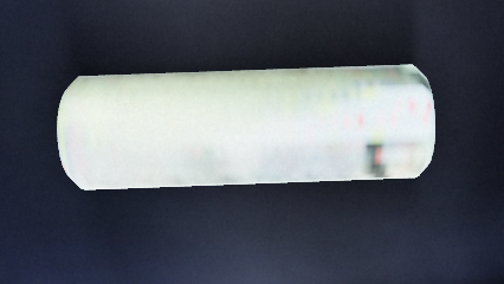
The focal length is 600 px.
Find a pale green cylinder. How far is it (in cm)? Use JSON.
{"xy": [340, 130], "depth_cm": 10.1}
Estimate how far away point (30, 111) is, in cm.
12.1
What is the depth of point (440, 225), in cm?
13.7
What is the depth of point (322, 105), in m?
0.102
